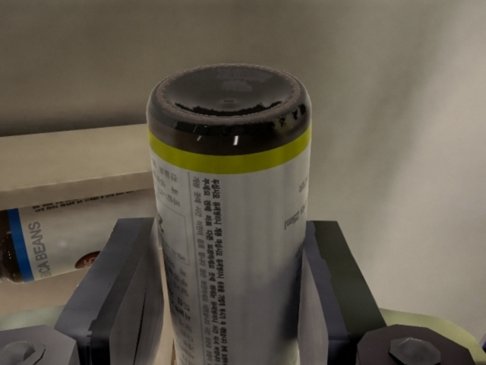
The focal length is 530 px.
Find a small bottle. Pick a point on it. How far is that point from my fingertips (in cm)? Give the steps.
Where the fingertips would meet: at (233, 270), depth ≈ 9.9 cm
Small bottle: at (241, 147), depth ≈ 6.8 cm
Ahead = object depth - fingertip depth = 6.8 - 9.9 = -3.1 cm
Right of the fingertips ≈ 0.1 cm
Down from the fingertips ≈ -2.1 cm
Total distance = √(ahead² + right² + down²) = √((-3.1)² + 0.1² + (-2.1)²) = 3.7 cm
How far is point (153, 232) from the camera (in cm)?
8.9
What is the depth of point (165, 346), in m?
0.24
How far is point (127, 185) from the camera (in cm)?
13.5
